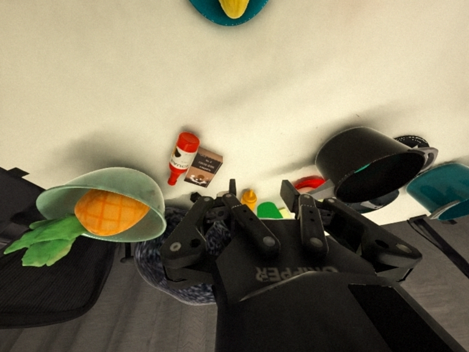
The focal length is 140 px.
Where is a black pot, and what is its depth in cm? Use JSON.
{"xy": [367, 184], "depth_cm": 26.1}
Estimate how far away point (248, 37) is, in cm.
15.3
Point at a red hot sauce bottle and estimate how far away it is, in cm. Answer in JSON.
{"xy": [179, 162], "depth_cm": 22.2}
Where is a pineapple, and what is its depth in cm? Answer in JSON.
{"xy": [102, 205], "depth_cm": 18.5}
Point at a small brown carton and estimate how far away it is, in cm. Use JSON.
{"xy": [200, 166], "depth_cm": 24.7}
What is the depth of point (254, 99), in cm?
19.6
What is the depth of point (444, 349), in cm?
2.7
